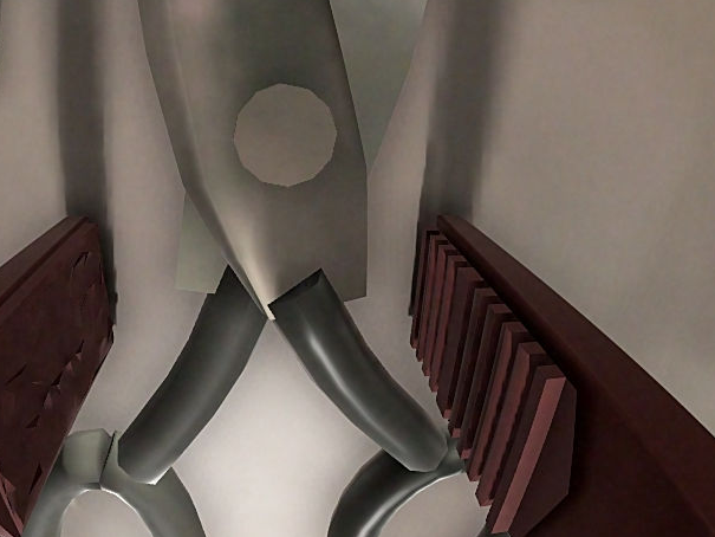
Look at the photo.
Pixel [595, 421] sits 4 centimeters from the camera.
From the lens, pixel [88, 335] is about 6 centimeters away.
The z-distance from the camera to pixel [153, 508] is 8 centimeters.
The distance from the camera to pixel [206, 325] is 7 centimeters.
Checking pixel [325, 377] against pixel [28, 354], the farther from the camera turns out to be pixel [325, 377].
